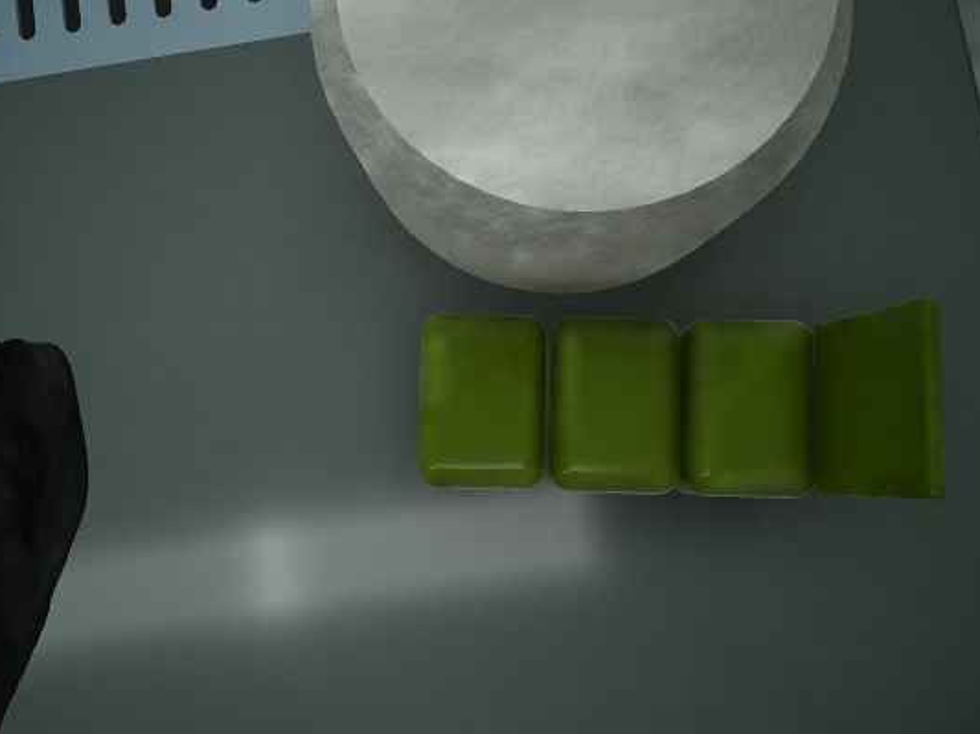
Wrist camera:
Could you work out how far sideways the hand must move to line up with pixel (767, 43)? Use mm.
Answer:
Right by 39 millimeters
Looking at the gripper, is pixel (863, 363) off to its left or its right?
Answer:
Right
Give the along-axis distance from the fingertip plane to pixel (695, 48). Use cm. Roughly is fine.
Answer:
About 7 centimeters
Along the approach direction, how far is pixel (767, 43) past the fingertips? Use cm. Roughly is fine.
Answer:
About 7 centimeters
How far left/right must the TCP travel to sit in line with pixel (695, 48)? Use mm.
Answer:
Right by 27 millimeters
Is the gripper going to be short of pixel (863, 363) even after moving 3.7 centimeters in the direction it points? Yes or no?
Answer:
Yes
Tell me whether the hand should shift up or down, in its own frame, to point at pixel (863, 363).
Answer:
Down
